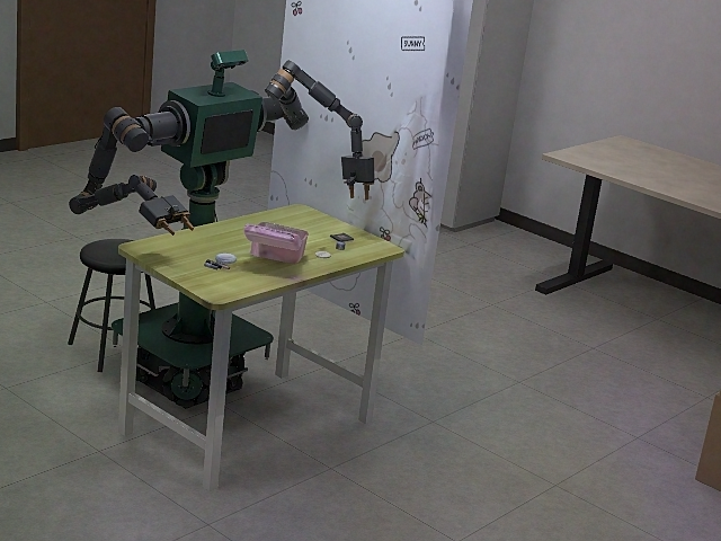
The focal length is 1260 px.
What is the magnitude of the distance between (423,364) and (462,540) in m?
1.357

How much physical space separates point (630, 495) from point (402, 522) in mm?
932

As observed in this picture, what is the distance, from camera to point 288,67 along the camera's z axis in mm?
4638

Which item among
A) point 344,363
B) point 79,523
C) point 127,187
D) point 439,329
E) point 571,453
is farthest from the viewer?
point 439,329

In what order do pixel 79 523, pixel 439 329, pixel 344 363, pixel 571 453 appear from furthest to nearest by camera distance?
pixel 439 329 > pixel 344 363 > pixel 571 453 > pixel 79 523

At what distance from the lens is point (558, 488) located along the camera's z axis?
472.5 centimetres

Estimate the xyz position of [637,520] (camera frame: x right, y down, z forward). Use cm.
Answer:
(100.3, 90.5, 458.0)

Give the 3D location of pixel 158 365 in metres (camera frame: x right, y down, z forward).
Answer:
(-0.792, 0.373, 4.949)

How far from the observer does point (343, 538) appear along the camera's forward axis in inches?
167.79

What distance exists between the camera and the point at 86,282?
5.256 m

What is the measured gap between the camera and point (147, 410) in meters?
4.606

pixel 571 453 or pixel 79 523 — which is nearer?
pixel 79 523

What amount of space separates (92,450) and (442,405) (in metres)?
1.465

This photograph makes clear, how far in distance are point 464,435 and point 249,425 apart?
33.67 inches

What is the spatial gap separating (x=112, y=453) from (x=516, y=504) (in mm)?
1482

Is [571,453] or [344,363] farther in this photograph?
[344,363]

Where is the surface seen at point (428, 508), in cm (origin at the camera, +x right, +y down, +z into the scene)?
(24.2, 84.7, 449.3)

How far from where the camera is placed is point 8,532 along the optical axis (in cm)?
407.7

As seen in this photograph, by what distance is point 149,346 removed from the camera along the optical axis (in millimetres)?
4897

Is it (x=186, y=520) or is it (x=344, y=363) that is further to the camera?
(x=344, y=363)

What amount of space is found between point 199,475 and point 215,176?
3.683ft

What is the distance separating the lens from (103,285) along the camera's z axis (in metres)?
5.993

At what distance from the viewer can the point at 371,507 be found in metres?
4.457
